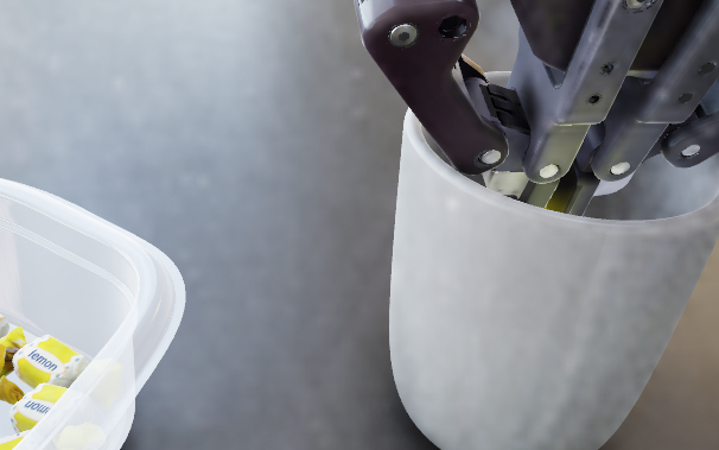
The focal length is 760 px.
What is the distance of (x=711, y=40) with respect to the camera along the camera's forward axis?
6.29 inches

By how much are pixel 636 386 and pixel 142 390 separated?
0.159 m

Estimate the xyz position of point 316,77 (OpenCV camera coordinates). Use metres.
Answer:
(-0.028, -0.094, 0.487)

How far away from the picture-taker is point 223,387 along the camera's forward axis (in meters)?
0.264

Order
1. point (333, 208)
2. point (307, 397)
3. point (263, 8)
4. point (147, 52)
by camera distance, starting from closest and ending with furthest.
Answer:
point (307, 397), point (333, 208), point (147, 52), point (263, 8)

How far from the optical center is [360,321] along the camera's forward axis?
29.8 centimetres

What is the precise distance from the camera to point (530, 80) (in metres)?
0.188

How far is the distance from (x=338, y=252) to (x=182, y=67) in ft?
0.697

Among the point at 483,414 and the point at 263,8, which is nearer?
the point at 483,414

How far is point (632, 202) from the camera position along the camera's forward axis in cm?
24.6

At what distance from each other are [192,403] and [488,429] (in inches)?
3.96

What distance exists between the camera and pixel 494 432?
220 millimetres

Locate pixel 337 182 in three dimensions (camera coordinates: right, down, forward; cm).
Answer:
(-1.1, -2.1, 38.3)

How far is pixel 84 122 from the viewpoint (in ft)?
1.350

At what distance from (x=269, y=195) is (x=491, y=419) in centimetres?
18.5

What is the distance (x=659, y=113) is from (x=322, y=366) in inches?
5.94

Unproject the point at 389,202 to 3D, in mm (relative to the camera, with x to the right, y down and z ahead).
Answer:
(15, -11, 372)

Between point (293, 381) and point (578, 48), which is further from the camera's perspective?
point (293, 381)

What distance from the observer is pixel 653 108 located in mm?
176

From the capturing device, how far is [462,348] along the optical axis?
0.207 meters

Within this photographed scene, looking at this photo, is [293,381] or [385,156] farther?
[385,156]

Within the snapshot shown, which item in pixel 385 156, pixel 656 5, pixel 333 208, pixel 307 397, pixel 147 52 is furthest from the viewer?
pixel 147 52

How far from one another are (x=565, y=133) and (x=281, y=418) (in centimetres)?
13.5
